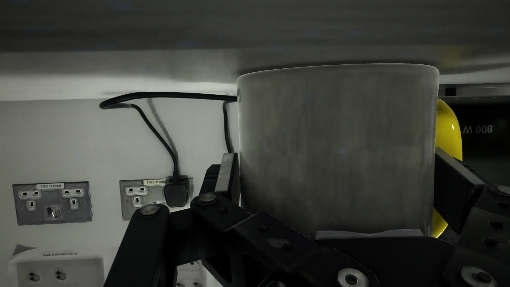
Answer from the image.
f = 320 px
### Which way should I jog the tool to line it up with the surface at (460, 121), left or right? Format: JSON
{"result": "right"}

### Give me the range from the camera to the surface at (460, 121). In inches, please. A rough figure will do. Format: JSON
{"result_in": 13}

